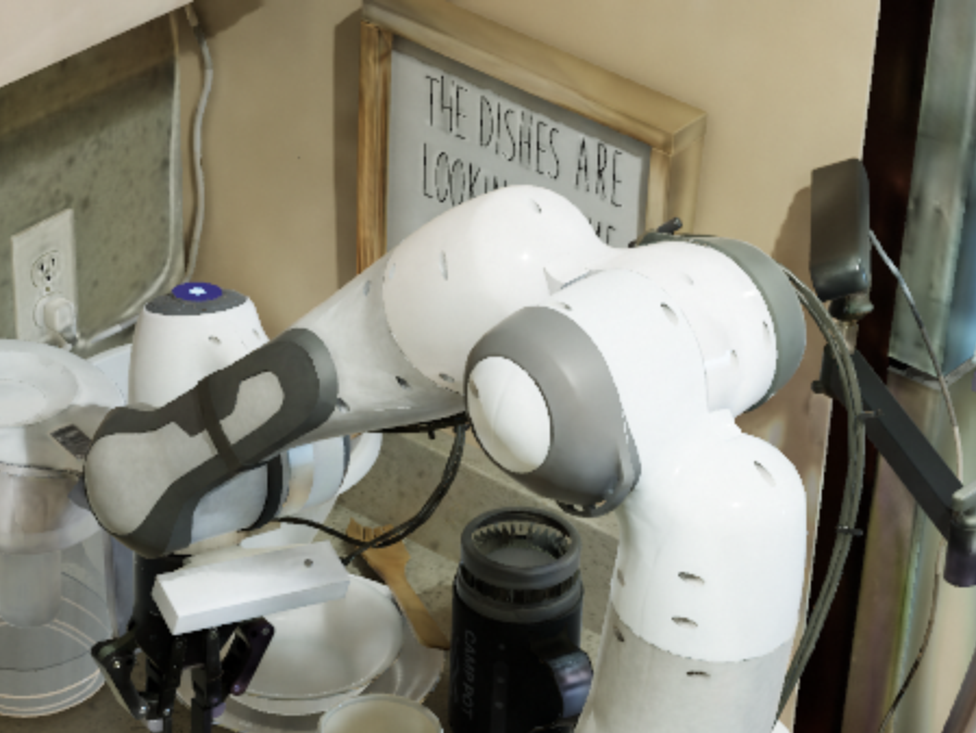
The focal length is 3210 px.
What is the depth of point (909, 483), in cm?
219.8
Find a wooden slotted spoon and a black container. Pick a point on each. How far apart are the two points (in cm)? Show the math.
Wooden slotted spoon: at (409, 601), depth ≈ 262.4 cm
Black container: at (507, 638), depth ≈ 247.7 cm
Offset across the image ≈ 8.6 cm
Depth offset = 262.4 - 247.7 = 14.7 cm
Distance = √(offset across the image² + depth offset²) = √(8.6² + 14.7²) = 17.0 cm
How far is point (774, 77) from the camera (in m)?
2.362
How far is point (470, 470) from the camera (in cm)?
270.3
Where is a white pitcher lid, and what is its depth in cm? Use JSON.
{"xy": [3, 412], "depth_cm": 247.1}
